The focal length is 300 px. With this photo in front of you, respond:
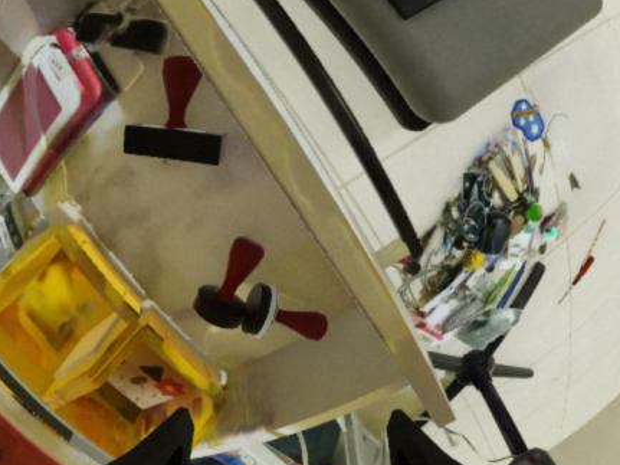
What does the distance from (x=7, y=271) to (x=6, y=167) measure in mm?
106

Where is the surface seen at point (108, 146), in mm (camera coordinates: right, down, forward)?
(-165, -71, 204)

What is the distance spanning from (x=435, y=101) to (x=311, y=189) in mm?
292

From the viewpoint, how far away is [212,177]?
0.221 meters

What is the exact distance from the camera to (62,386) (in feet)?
0.574

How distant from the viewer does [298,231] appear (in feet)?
0.790

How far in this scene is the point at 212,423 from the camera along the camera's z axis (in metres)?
0.227

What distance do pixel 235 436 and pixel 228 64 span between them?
25.7 cm

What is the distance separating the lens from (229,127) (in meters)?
0.208

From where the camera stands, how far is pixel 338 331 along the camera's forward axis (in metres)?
0.259

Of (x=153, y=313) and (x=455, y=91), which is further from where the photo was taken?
(x=455, y=91)

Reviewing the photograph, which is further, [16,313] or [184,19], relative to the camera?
[16,313]

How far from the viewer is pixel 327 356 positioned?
241mm

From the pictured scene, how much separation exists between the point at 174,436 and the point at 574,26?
24.17 inches

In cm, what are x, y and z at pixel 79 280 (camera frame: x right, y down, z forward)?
(-23.2, 5.0, 24.3)

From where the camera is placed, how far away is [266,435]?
0.655 ft

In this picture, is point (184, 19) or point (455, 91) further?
point (455, 91)
